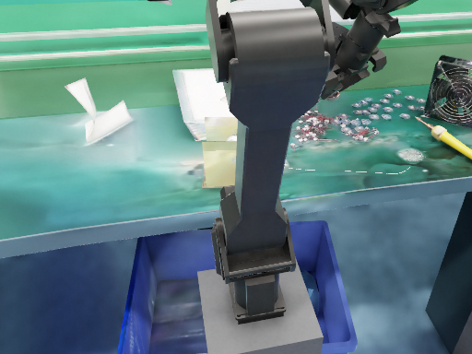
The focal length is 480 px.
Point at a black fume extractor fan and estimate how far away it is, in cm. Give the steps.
Pixel: (459, 94)
Endpoints: (454, 123), (470, 60)
Size in the image = √((470 − 454)² + (123 − 60)²) = 65 px
Physical size ≈ 13.0 cm
Depth = focal length × physical size / size in the image = 480 × 13.0 / 65 = 96.0 cm
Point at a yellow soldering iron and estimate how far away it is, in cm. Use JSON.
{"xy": [442, 132], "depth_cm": 93.0}
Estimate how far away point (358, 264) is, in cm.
169.8
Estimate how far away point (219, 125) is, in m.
0.81
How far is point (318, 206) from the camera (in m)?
0.81
